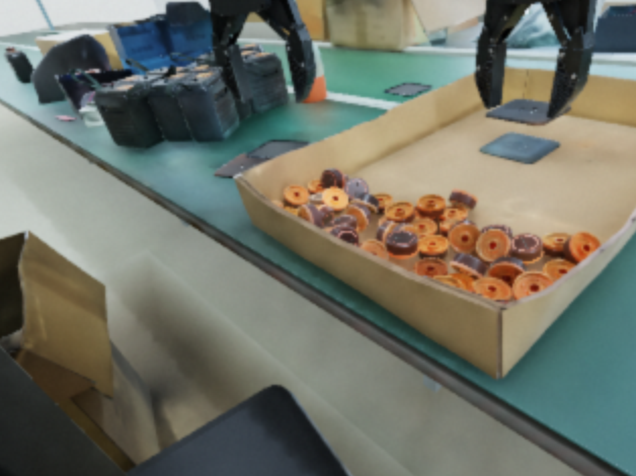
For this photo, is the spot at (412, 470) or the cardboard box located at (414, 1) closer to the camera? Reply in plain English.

Comparing the spot at (412, 470) with the cardboard box located at (414, 1), the nearer to the camera is the spot at (412, 470).

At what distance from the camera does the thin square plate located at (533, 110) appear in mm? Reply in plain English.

From the viewpoint of this photo, the thin square plate located at (533, 110) is 457mm away.

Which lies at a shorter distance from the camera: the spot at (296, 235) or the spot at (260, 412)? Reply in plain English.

Depth-wise, of the spot at (296, 235) and the spot at (260, 412), the nearer is the spot at (296, 235).

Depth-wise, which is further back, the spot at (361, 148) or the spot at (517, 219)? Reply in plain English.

Of the spot at (361, 148) and the spot at (517, 219), the one with the larger depth is the spot at (361, 148).

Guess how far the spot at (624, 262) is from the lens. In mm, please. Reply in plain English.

Seen from the camera, the spot at (624, 262) lies at a depth of 294mm.

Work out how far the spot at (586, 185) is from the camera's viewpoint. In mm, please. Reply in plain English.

The depth of the spot at (586, 185) is 390mm.

